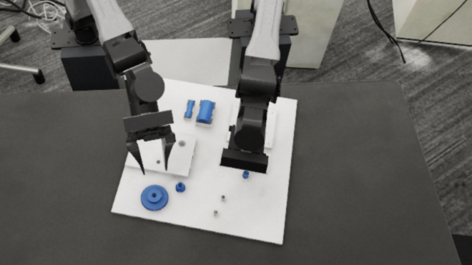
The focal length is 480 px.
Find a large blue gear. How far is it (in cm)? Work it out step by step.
Location: (158, 201)
Endpoints: (141, 197), (168, 197)
Span in the image = 168 − 141 = 27 px
Physical span ≈ 6.2 cm
Depth = focal length × physical span ÷ span in the image = 480 × 6.2 ÷ 27 = 110.2 cm
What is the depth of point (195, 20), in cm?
237.4
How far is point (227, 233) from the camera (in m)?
1.04
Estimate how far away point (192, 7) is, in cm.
241.9
